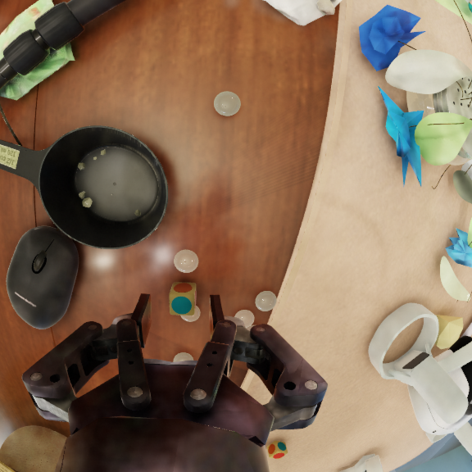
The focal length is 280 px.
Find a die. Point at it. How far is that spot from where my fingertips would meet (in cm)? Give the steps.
Where the fingertips would meet: pixel (180, 304), depth ~ 19.6 cm
Die: pixel (185, 295), depth ~ 20.6 cm
Forward = object depth - fingertip depth = 20.6 - 19.6 = 1.0 cm
Right of the fingertips ~ 0.3 cm
Down from the fingertips ~ -0.4 cm
Straight-line distance = sqrt(forward**2 + right**2 + down**2) = sqrt(1.0**2 + 0.3**2 + (-0.4)**2) = 1.1 cm
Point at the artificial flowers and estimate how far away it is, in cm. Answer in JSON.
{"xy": [462, 132], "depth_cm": 13.1}
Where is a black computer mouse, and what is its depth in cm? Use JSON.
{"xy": [37, 255], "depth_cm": 19.6}
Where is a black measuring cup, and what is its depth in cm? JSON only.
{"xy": [118, 201], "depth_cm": 20.9}
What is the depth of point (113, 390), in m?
0.101
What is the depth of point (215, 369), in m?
0.108
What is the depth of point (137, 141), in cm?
16.3
